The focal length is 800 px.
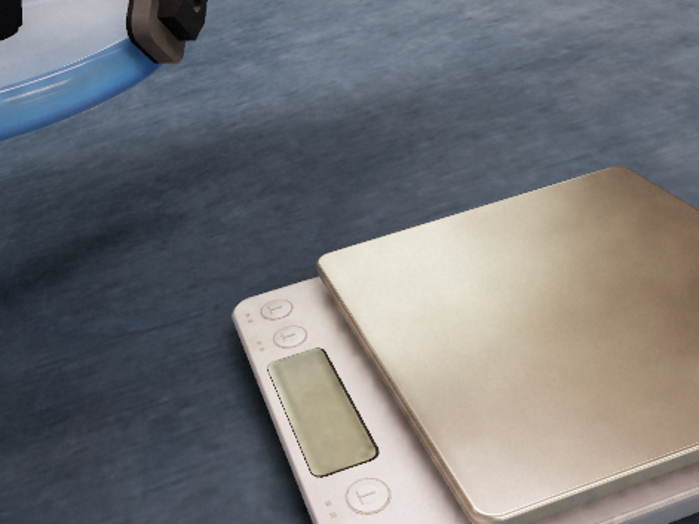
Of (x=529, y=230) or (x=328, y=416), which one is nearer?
(x=328, y=416)

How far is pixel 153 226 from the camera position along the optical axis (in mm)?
295

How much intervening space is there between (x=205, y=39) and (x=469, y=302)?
34.6cm

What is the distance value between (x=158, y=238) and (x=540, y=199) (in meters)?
0.134

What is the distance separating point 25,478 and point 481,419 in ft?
0.367

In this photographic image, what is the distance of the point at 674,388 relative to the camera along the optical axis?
168mm

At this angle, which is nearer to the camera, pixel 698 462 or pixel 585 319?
pixel 698 462

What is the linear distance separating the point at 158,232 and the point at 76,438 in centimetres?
10.4

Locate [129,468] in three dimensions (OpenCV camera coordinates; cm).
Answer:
(-5.3, 5.0, 19.3)

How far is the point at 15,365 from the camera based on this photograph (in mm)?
233

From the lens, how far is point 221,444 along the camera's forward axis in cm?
19.6

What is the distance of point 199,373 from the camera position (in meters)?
0.220

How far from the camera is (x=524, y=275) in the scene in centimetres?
20.7

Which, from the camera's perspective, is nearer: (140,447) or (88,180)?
(140,447)

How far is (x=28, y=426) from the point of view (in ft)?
0.689

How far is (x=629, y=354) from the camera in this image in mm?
178

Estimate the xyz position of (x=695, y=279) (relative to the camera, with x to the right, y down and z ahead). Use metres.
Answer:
(0.080, 0.004, 0.197)
